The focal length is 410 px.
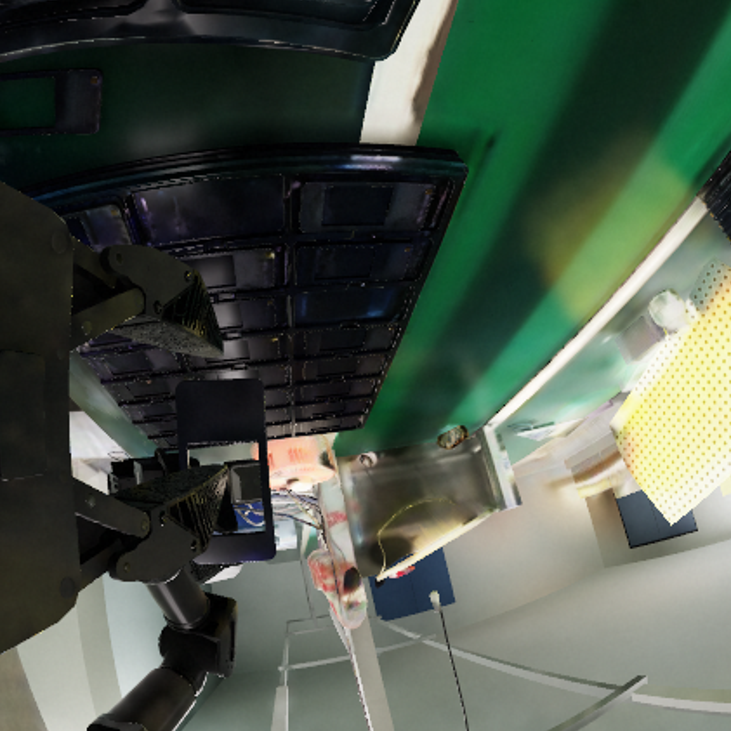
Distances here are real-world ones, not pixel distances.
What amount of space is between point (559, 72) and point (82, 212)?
392 millimetres

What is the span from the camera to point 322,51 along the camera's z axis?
10.4cm

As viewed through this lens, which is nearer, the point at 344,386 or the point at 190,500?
the point at 190,500

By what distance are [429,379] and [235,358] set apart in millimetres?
370

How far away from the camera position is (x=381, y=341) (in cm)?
50.1

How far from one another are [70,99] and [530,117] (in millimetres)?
359

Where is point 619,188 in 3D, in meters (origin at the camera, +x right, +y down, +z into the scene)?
(0.289, -0.205, 0.372)

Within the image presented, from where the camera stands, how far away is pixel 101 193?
0.754ft

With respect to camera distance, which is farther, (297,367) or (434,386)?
(434,386)

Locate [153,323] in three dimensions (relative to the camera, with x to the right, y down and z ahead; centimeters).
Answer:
(-7.0, -1.4, 12.1)

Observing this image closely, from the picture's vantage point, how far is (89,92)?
0.609 ft

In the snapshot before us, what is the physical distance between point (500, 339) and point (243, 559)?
1.781 ft

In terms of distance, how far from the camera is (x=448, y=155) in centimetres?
29.6

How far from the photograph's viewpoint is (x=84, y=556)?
8.2cm

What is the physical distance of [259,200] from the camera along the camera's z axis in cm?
28.7

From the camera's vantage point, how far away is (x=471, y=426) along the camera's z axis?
3.406ft

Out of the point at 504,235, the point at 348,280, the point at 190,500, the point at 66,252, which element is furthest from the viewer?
the point at 504,235
